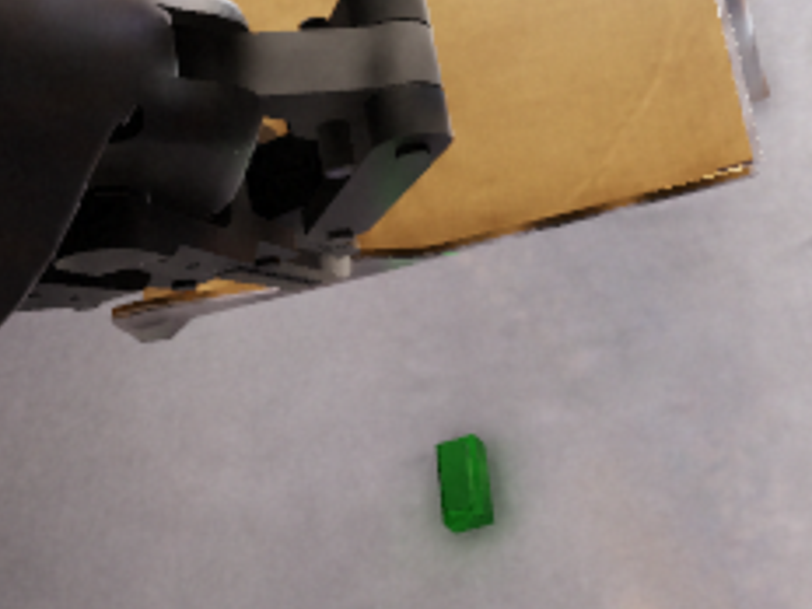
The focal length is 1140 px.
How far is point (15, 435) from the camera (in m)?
0.516
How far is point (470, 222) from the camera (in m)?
0.302
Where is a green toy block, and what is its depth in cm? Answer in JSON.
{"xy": [470, 509], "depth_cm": 40.2}
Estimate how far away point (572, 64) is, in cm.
30.7
